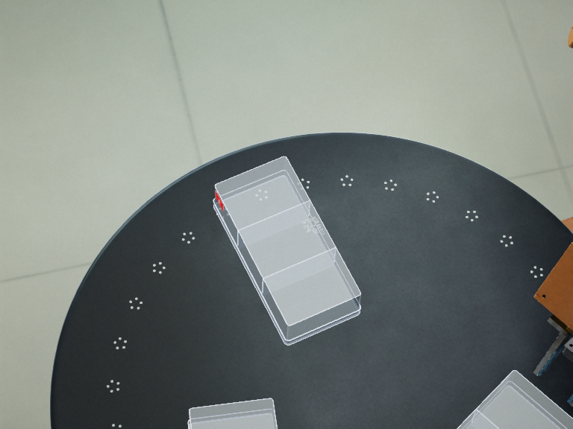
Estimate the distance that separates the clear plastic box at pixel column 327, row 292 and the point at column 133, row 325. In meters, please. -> 0.24 m
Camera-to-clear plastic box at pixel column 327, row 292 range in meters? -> 2.05 m
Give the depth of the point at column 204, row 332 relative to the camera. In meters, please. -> 2.09 m
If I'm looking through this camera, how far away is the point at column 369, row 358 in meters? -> 2.08 m
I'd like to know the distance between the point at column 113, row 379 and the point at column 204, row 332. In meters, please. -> 0.12 m
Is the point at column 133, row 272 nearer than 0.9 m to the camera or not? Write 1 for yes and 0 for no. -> 0
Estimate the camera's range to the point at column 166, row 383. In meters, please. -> 2.06 m
